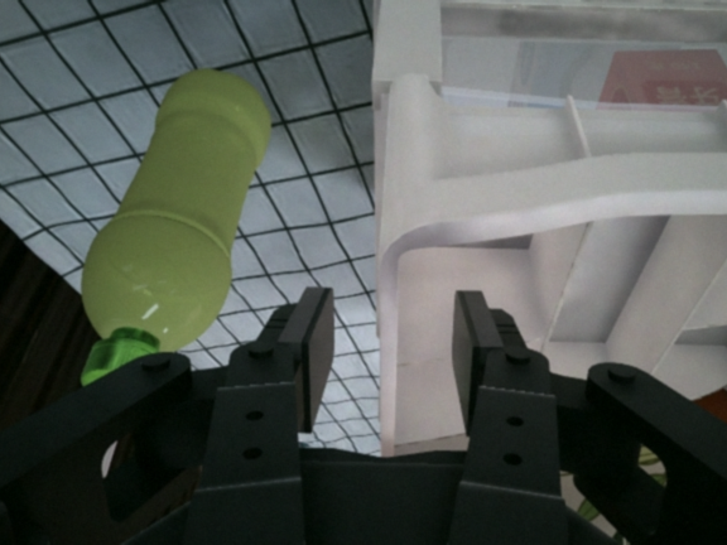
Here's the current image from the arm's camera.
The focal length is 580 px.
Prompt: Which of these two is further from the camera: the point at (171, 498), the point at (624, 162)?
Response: the point at (624, 162)

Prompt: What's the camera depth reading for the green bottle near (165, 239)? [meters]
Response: 0.275 m

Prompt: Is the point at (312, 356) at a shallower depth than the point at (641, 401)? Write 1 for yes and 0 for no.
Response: 0

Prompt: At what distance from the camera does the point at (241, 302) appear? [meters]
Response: 0.559 m

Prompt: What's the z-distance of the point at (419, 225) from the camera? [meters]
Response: 0.127 m

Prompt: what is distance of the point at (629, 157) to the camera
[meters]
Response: 0.139 m

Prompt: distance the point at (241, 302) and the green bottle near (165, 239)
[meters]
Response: 0.288 m

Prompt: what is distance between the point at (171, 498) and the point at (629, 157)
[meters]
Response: 0.127 m

